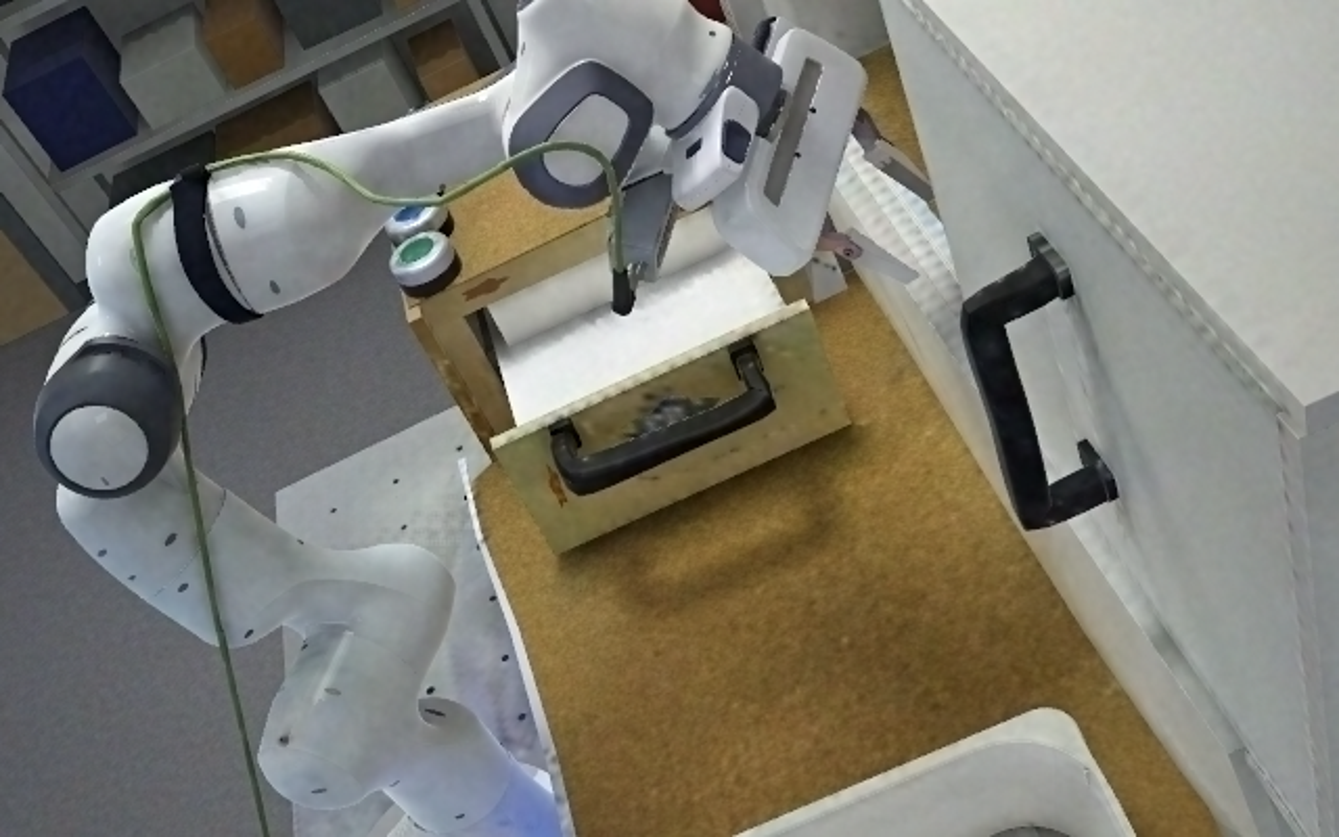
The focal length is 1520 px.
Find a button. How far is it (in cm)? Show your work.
Location: (409, 277)
Edge pixels: (395, 279), (455, 249)
Size in the image = √((455 - 395)² + (279 - 249)²) = 67 px
Actual size ≈ 7.0 cm
Depth = focal length · actual size / size in the image = 1520 · 7.0 / 67 = 158.8 cm
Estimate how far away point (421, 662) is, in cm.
131.3
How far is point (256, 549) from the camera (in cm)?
122.6
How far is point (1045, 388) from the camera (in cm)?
102.1
